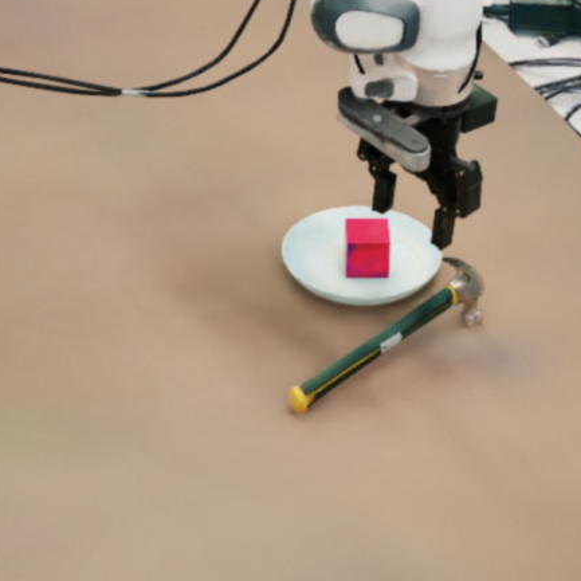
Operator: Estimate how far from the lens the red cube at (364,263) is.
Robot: About 13.8 ft
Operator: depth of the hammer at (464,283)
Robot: About 13.4 ft
